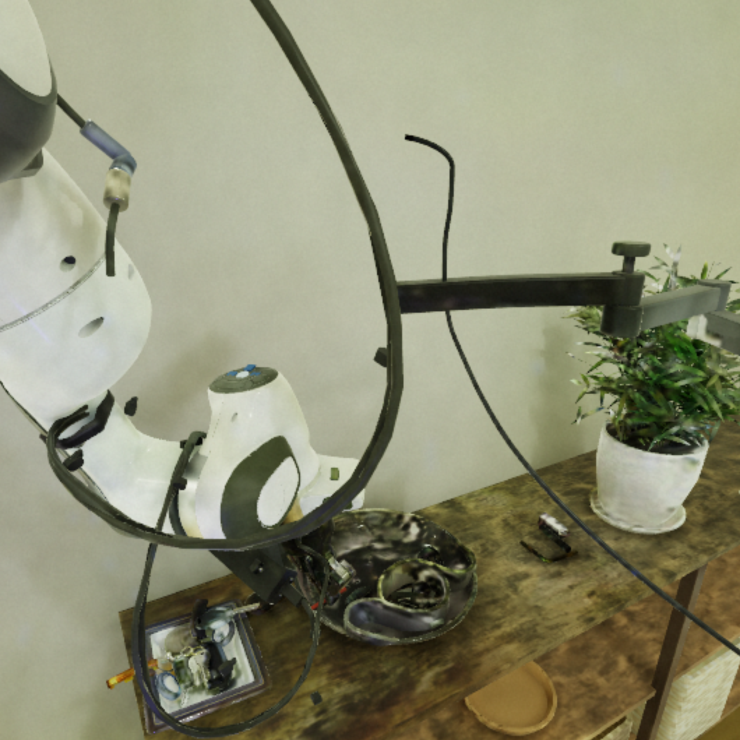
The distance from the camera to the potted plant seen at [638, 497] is 951 mm.
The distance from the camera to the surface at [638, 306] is 412 mm.
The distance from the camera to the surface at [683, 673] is 1096 mm.
